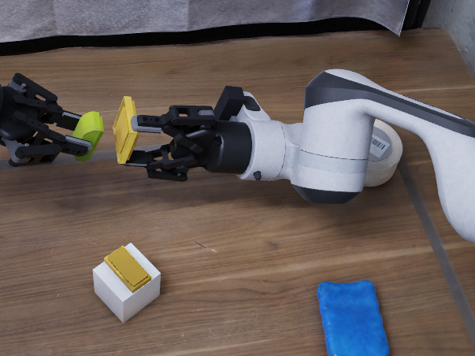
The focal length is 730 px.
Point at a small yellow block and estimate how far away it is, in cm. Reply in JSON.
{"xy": [124, 262], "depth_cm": 99.4}
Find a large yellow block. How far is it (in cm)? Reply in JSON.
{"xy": [122, 127], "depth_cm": 96.4}
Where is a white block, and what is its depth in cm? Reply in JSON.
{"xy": [122, 301], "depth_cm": 97.4}
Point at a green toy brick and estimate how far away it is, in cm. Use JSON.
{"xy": [90, 124], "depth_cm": 91.1}
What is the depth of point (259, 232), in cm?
115.3
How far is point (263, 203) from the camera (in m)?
1.189
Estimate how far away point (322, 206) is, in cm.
120.3
